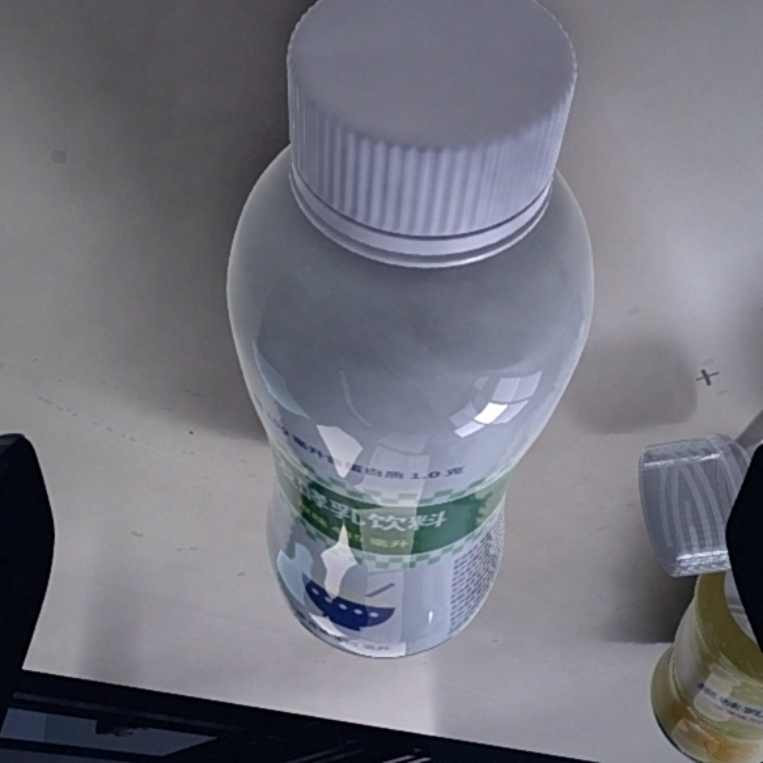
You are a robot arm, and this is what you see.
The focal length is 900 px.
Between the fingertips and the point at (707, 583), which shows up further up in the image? The fingertips.
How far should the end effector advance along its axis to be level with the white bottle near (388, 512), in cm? 2.3 centimetres.
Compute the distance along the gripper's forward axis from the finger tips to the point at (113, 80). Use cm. 6.2 centimetres.
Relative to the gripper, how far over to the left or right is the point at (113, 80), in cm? 4.7 centimetres left.
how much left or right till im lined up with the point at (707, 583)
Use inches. 5.2 inches right.
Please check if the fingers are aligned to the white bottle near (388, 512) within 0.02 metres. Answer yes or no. No.
